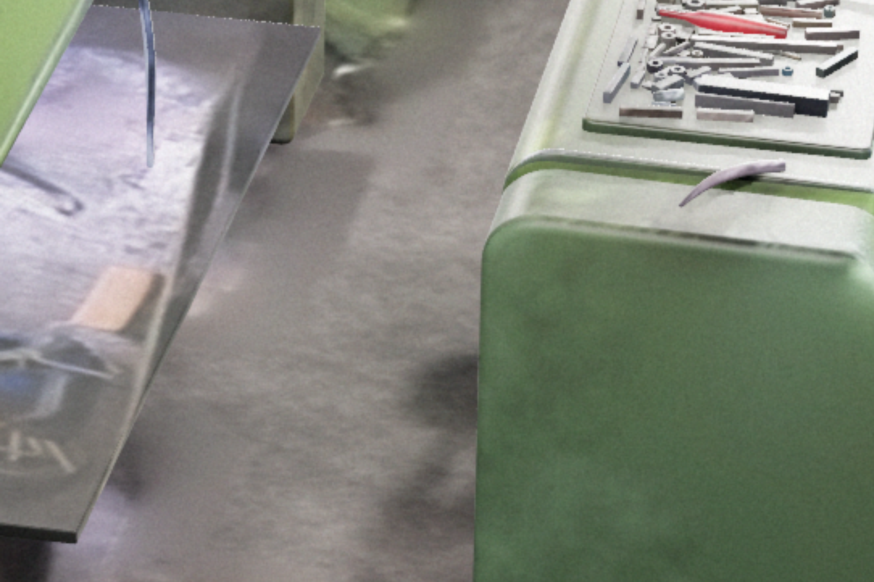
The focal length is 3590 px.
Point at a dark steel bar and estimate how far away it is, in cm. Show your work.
Position in the image: (815, 100)
Edge pixels: (698, 87), (828, 104)
Size in pixels = √((828 - 698)² + (104 - 87)²) = 131 px
Real size ≈ 12.6 cm
Distance = focal length × real size / size in pixels = 3590 × 12.6 / 131 = 345.3 cm
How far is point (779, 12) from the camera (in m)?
3.595
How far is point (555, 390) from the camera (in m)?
3.359
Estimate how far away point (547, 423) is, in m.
3.378
